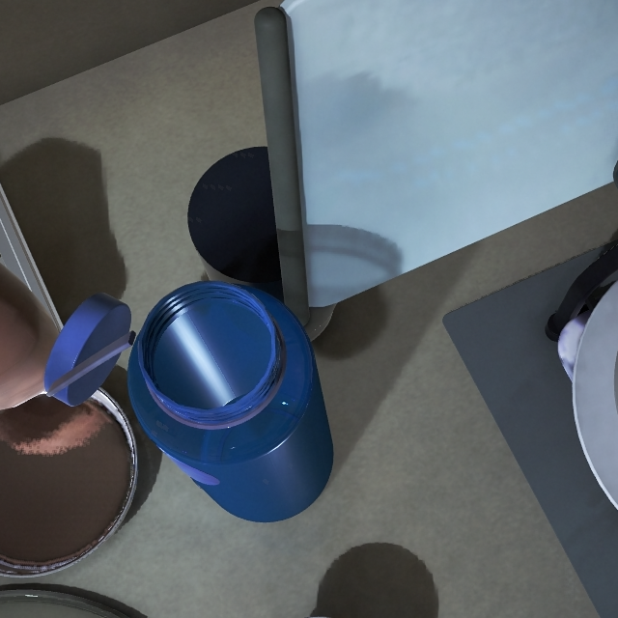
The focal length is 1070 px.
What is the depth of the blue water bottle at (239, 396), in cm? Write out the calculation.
True size ≈ 17.6 cm
Edge pixels: (86, 298), (332, 456)
Apparent size = sqrt((332 - 86)^2 + (456 - 298)^2) = 292 px
Depth = focal length * true size / apparent size = 1070 * 17.6 / 292 = 64.5 cm
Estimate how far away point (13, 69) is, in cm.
80.3
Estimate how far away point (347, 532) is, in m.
0.732
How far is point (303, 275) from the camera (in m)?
0.596
